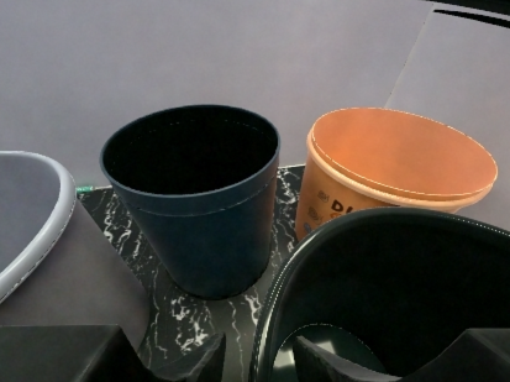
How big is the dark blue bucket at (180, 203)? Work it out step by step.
Real size ≈ 33.3 cm
Edge pixels: (163, 110), (265, 270)
Apparent size = sqrt((265 - 163)^2 + (270 - 110)^2) = 190 px
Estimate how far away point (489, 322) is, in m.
0.177
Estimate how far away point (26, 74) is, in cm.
38.8
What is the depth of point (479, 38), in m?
0.347
